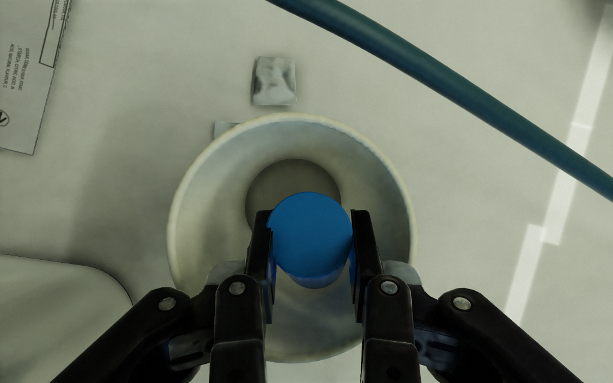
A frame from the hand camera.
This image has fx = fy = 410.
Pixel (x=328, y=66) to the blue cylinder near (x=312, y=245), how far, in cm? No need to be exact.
Around 15 centimetres.
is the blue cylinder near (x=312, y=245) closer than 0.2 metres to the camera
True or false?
true
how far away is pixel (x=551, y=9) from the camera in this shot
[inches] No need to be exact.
Looks like 10 inches.
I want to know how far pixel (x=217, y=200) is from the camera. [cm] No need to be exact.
That's 19 centimetres.
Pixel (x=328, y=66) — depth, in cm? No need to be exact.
Its depth is about 26 centimetres.
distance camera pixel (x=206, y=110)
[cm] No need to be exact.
It's 26 centimetres away.
